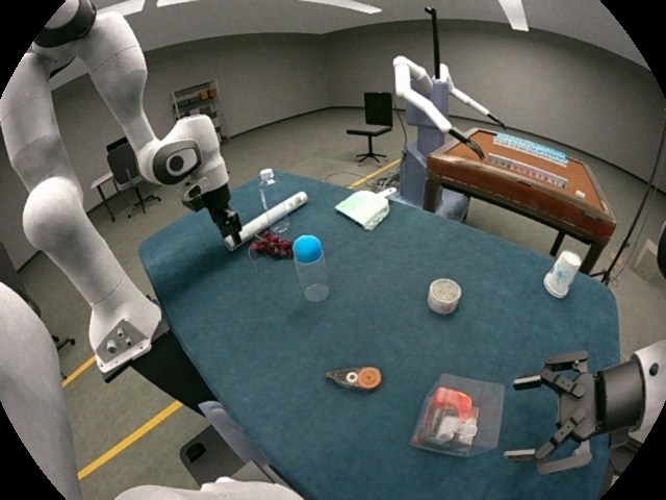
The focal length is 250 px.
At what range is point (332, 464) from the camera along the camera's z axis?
25.5 centimetres

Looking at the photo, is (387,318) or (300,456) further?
(387,318)

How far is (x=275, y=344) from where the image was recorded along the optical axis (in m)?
0.423

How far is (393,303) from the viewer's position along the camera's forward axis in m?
0.469

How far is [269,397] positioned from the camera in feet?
1.125

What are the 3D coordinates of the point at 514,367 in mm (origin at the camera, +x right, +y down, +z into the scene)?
(309, 199, 318)

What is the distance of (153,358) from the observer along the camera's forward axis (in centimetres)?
44.0

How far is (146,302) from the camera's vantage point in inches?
17.58

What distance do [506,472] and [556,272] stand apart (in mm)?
414

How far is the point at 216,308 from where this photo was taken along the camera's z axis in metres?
0.499

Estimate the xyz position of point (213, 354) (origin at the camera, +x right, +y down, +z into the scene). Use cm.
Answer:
(-22.4, 19.6, 40.9)

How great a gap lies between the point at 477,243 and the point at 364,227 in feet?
0.998

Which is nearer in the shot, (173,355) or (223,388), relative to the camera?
(223,388)

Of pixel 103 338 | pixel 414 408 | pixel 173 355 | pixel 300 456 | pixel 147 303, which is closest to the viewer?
pixel 300 456

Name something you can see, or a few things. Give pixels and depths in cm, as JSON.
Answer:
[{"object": "dustpan", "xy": [370, 207], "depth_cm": 70.4}, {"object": "clear water bottle", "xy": [267, 196], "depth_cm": 62.3}, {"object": "clear box", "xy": [474, 405], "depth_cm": 21.9}, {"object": "blue capped container", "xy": [318, 291], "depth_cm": 47.4}]

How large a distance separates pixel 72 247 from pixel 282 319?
0.412 meters

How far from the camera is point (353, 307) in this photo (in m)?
0.472

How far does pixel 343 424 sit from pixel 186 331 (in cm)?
36.6
